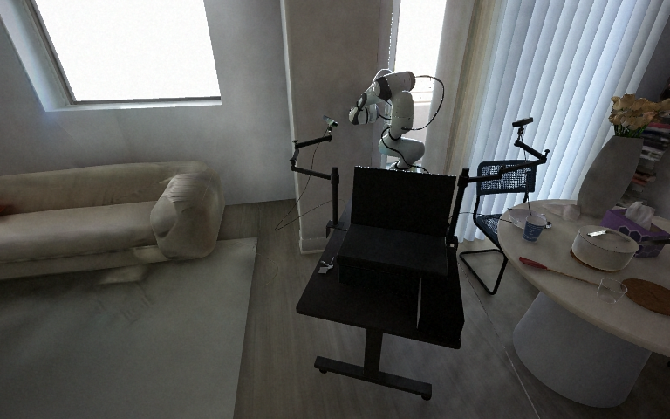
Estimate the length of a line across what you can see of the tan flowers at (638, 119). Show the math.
Actual size ≈ 20.0 cm
Opposite edges: (636, 137), (641, 97)
Size in the image = √((641 - 636)² + (137 - 97)²) = 40 px
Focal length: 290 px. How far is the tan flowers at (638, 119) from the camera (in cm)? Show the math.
Depth = focal length · actual size / size in the image = 290 · 20.0 / 40 = 145.0 cm
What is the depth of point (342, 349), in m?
1.811
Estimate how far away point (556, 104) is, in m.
2.283
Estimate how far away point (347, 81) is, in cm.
202.7
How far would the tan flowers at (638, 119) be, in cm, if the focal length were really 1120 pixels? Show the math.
Depth = focal length · actual size / size in the image = 1120 · 20.0 / 40 = 560.0 cm
